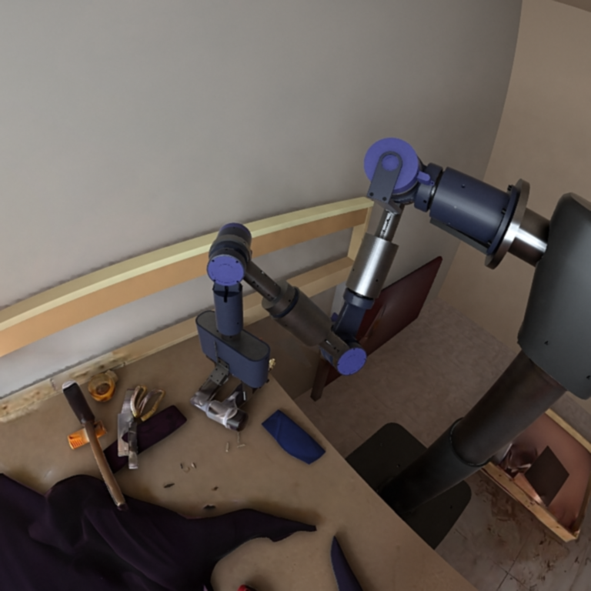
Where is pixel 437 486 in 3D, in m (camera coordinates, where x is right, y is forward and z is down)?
(0.424, 0.724, 0.571)

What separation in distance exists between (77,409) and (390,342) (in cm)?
213.7

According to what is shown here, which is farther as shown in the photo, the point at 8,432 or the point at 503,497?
the point at 503,497

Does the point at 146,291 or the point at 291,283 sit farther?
the point at 291,283

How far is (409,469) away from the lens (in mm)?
857

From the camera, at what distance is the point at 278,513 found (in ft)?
1.64

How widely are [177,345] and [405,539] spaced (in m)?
0.75

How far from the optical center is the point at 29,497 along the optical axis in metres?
0.38

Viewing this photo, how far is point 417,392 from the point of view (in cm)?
193.6

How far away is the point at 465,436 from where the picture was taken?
0.62 meters

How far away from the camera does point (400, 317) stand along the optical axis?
2158mm

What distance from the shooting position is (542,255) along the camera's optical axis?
0.39 m

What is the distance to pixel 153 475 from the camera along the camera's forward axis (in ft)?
1.71

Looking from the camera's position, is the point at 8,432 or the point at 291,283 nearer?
the point at 8,432

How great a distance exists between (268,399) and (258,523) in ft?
1.01

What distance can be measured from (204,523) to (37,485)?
1.363 feet

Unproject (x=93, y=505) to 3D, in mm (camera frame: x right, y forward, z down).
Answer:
(-395, 407, 412)
